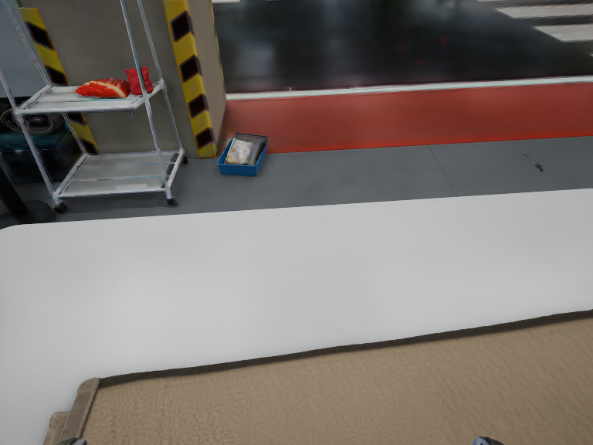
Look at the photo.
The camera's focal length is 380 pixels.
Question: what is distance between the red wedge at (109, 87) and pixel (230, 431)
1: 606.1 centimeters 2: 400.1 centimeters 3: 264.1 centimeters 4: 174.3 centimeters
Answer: 4

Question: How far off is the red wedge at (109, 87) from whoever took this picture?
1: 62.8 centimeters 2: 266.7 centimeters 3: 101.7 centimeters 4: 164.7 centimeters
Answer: 4

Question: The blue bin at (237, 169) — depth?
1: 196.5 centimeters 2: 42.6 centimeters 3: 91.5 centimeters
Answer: 1

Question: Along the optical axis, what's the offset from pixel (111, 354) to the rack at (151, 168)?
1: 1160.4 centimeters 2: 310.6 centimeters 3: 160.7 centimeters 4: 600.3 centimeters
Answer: 3

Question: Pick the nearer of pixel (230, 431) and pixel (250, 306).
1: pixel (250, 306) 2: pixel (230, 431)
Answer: 2

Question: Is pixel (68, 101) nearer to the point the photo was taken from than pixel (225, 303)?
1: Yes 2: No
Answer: 2

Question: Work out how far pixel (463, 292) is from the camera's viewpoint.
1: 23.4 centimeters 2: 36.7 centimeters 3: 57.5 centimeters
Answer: 2

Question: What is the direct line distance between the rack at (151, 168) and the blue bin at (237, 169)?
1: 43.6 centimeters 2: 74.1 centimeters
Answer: 1

